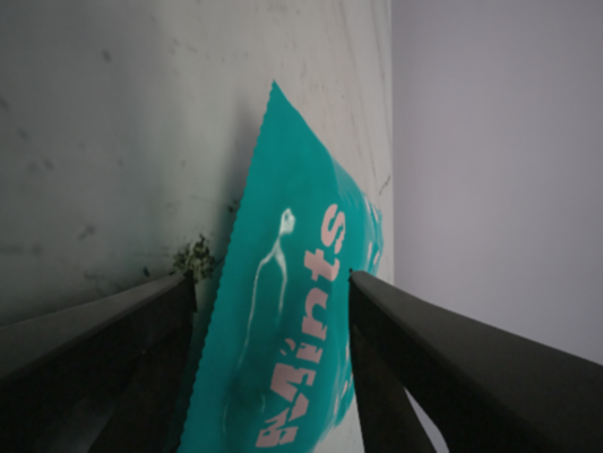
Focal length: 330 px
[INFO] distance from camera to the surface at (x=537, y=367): 3.6 centimeters
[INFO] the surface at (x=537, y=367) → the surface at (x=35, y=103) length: 8.6 centimeters
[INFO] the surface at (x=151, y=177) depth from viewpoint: 8.5 centimeters
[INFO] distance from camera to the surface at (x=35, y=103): 6.0 centimeters
